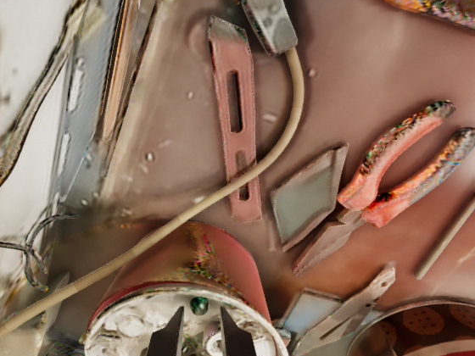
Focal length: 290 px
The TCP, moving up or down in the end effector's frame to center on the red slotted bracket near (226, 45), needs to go 16cm up.
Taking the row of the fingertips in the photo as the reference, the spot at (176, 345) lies below it.
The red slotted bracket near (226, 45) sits 18cm from the camera.
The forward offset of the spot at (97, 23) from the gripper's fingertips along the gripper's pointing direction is 3cm.
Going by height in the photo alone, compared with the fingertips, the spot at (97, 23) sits higher.
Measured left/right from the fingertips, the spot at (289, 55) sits 5cm to the right.
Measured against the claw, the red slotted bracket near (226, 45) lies right.
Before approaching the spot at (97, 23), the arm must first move 6cm to the left and 17cm up.
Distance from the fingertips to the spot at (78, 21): 18cm.
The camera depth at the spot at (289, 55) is 18cm.
